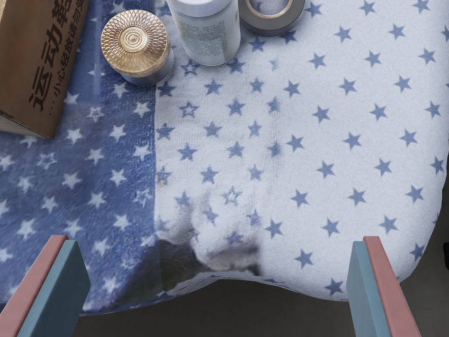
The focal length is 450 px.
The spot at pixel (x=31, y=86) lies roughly 247 millimeters from the fingertips.
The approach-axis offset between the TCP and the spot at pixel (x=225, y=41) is 231 millimeters.
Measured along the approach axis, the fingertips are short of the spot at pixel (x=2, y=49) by 168 millimeters.
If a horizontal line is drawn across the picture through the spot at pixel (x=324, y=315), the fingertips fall above it.
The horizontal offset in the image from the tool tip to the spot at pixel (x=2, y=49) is 148 millimeters to the left.
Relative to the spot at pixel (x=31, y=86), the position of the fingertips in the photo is lower.
